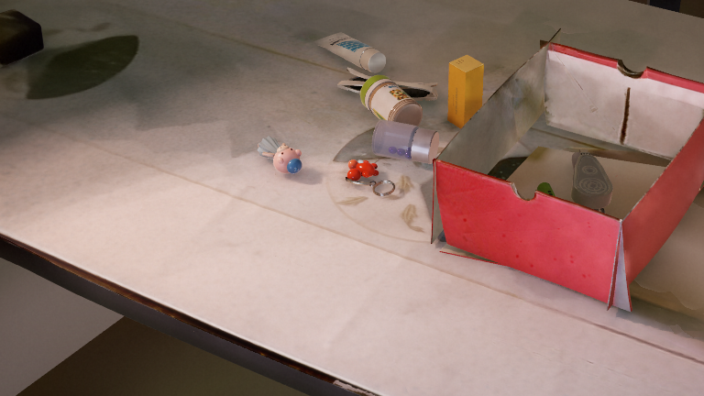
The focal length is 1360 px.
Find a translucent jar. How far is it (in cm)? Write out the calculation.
Location: (397, 136)
Edges: (372, 135), (412, 143)
Span in pixels = √((412 - 372)² + (143 - 135)²) = 41 px
Actual span ≈ 4.7 cm
Distance = focal length · actual span / span in pixels = 1360 · 4.7 / 41 = 155.9 cm
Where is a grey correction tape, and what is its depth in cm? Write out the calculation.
Location: (588, 177)
Edges: (572, 176), (611, 182)
Span in pixels = √((611 - 572)² + (182 - 176)²) = 39 px
Actual span ≈ 4.0 cm
Distance = focal length · actual span / span in pixels = 1360 · 4.0 / 39 = 139.5 cm
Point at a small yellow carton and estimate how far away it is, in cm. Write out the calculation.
Location: (470, 70)
Edges: (448, 91), (483, 92)
Span in pixels = √((483 - 448)² + (92 - 91)²) = 35 px
Actual span ≈ 4.0 cm
Distance = focal length · actual span / span in pixels = 1360 · 4.0 / 35 = 155.4 cm
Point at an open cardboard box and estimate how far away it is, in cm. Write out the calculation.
Location: (654, 128)
Edges: (462, 126), (686, 211)
Span in pixels = √((686 - 462)² + (211 - 126)²) = 240 px
Actual span ≈ 24.6 cm
Distance = focal length · actual span / span in pixels = 1360 · 24.6 / 240 = 139.4 cm
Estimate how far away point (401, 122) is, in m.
1.549
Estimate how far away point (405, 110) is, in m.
1.543
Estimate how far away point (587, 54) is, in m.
1.500
